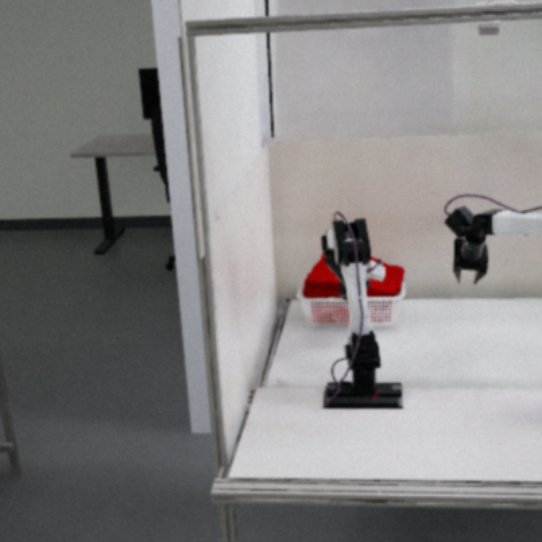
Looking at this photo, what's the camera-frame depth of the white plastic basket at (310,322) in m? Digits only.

2.93

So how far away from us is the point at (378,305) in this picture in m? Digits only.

2.87

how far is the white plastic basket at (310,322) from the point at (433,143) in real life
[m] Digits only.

0.70

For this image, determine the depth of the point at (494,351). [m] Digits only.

2.69

